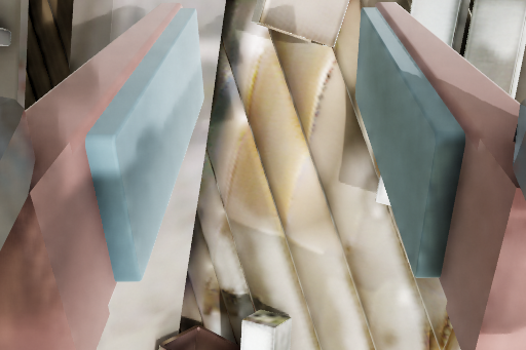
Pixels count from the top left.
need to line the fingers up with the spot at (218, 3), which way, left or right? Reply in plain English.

Going by the photo, left.

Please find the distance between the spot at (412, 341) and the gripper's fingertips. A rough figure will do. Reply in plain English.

About 11 cm.

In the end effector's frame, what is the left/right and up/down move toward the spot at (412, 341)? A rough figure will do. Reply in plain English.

Go 4 cm to the right and 10 cm down.

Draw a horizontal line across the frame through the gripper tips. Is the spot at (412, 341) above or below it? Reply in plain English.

In the frame, the spot at (412, 341) is below the gripper tips.

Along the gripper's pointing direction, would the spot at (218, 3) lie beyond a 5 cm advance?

Yep

